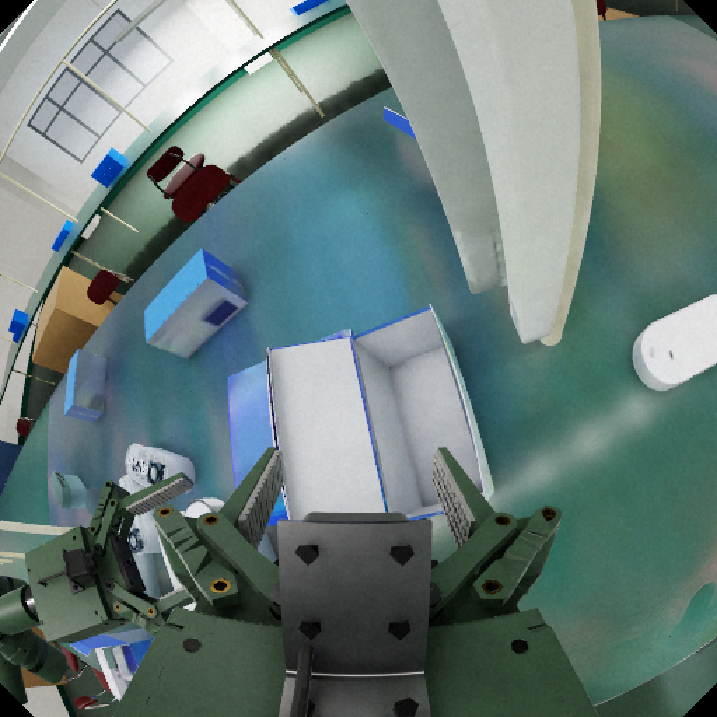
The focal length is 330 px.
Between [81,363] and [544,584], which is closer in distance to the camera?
[544,584]

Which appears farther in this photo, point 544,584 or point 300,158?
point 300,158

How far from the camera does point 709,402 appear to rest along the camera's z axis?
219mm

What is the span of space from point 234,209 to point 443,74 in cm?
72.3

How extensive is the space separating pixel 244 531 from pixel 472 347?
1.048ft

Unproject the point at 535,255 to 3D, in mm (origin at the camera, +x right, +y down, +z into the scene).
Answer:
(93, -54, 152)

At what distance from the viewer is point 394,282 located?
440 mm

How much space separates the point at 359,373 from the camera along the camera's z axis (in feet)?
0.999

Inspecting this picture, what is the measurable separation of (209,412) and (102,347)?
2.143 ft

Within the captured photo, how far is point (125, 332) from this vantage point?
2.551 ft

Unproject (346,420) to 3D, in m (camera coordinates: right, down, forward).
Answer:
(-0.010, 0.053, 0.281)

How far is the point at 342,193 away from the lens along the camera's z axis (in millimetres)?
544

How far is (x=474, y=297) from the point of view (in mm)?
384

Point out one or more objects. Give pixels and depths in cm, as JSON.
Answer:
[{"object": "folding carton", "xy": [188, 298], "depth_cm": 48.3}, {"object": "white oblong block", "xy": [677, 346], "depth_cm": 23.4}]

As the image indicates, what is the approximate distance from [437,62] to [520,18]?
0.166ft

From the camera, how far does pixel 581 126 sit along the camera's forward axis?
96 mm

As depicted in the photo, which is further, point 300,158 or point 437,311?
point 300,158

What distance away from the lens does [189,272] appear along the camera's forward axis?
1.642ft
